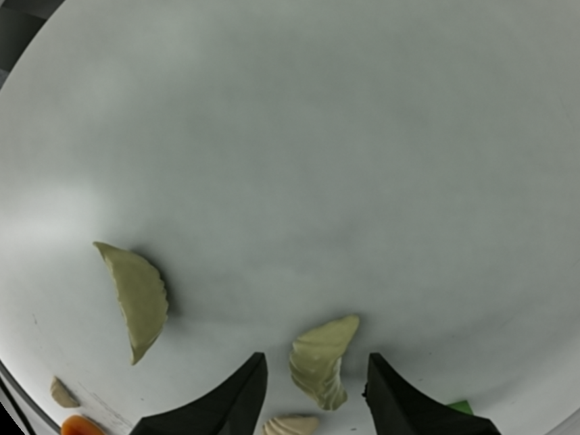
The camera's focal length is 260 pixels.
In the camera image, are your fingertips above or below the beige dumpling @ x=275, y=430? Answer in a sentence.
The fingertips appear above the beige dumpling @ x=275, y=430 in the camera image.
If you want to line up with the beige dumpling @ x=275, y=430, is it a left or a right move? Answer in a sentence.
For alignment with the beige dumpling @ x=275, y=430, the direction of travel is left.
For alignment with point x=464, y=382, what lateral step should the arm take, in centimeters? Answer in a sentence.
To line the gripper up with point x=464, y=382, it needs to move 10.2 cm to the right.
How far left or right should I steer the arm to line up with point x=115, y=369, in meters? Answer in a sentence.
The lateral move that lines the hand up with point x=115, y=369 is 0.158 m to the left.
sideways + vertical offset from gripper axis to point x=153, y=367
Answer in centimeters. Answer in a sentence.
The sideways and vertical offset from the gripper's axis to point x=153, y=367 is 11.0 cm to the left and 3.5 cm down.
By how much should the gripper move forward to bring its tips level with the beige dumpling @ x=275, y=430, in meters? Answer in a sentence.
Along the gripper's pointing direction, the beige dumpling @ x=275, y=430 lies ahead of the fingertips by 0.015 m.
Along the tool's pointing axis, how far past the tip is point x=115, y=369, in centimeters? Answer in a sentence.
The along-axis distance from the fingertips to point x=115, y=369 works out to 2.5 cm.
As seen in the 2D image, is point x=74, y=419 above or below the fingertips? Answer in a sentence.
In the 2D image, point x=74, y=419 is below the fingertips.
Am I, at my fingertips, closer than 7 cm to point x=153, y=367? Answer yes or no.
No.
